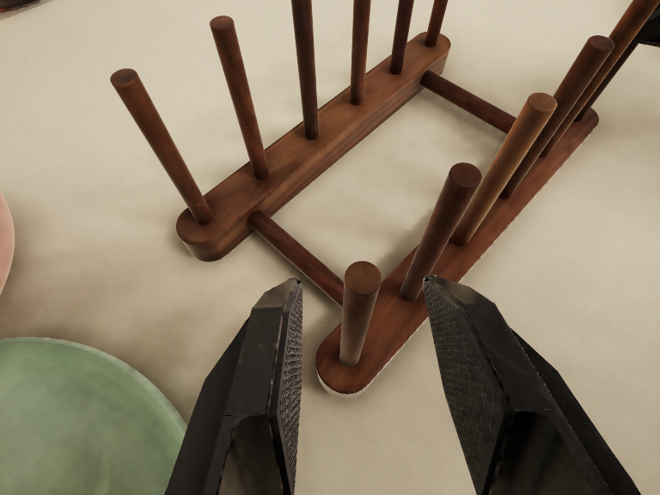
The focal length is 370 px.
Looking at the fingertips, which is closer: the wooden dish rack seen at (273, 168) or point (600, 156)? wooden dish rack
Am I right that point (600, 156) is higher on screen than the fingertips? yes
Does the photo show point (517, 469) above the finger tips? no
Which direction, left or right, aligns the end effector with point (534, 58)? right
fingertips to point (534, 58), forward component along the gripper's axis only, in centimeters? 20.9
